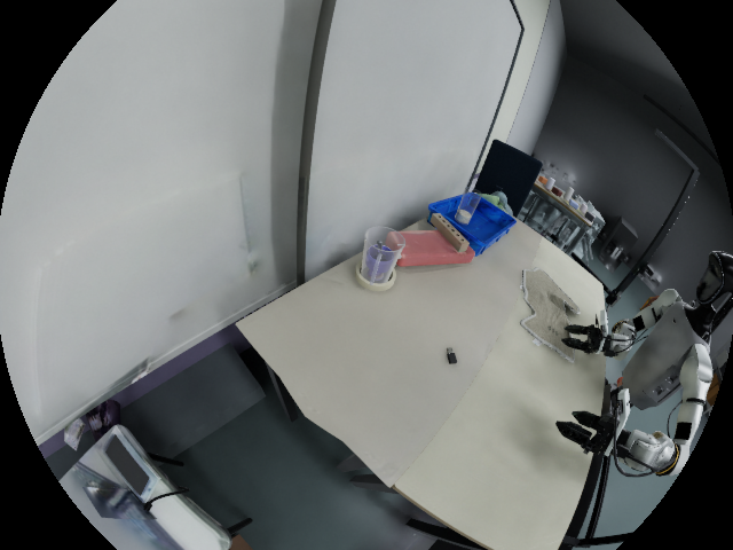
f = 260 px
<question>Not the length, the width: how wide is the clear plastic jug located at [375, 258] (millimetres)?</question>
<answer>Around 76 millimetres</answer>
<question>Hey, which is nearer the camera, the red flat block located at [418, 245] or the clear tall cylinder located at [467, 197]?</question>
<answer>The red flat block</answer>
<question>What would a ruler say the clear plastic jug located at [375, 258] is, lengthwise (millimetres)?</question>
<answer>Around 130 millimetres</answer>
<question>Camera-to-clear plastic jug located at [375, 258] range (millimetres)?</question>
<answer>Around 530 millimetres</answer>
